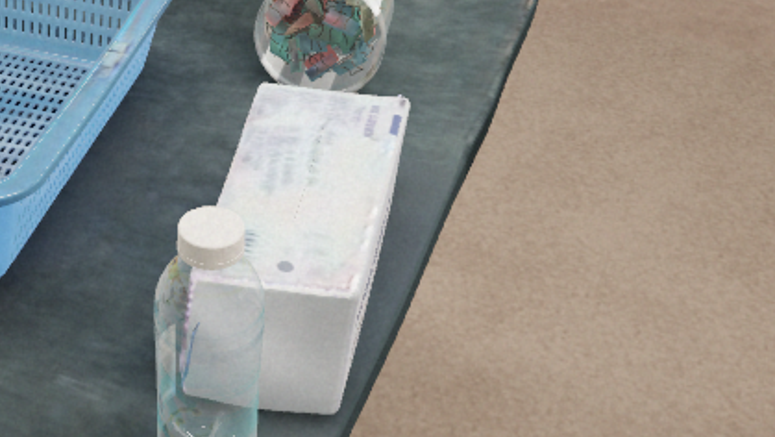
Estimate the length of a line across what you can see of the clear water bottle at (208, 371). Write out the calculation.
Physical size ≈ 5.0 cm
Edge pixels: (157, 371), (260, 371)
Size in the image = 260 - 157 = 103 px
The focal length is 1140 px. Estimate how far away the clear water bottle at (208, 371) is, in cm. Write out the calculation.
Depth = focal length × physical size / size in the image = 1140 × 5.0 / 103 = 55.3 cm
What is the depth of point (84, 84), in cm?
70.4
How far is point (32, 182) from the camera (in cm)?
63.2
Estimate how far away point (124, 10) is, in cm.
88.1
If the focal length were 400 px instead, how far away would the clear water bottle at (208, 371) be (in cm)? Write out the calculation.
Depth = focal length × physical size / size in the image = 400 × 5.0 / 103 = 19.4 cm
